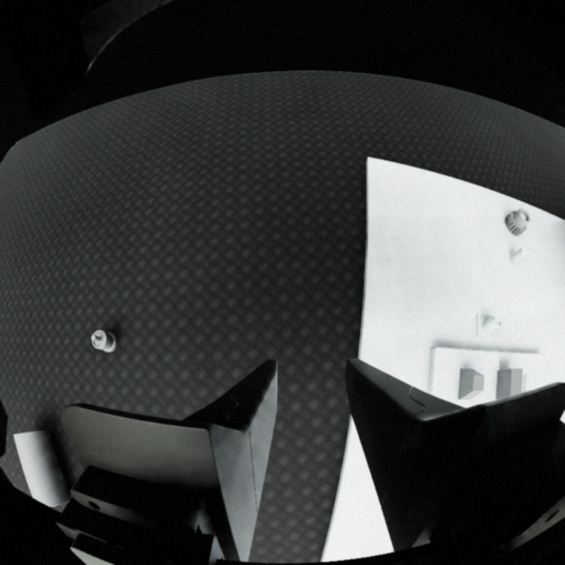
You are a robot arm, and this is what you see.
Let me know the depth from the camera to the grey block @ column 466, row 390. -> 14.6 cm
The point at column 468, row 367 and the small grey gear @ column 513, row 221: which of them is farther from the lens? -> the small grey gear @ column 513, row 221
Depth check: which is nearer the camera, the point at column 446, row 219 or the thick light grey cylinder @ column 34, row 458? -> the thick light grey cylinder @ column 34, row 458
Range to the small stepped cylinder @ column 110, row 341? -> 17.4 cm
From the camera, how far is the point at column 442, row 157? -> 24.1 cm
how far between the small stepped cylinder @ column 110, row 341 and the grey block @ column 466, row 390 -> 24.2 cm
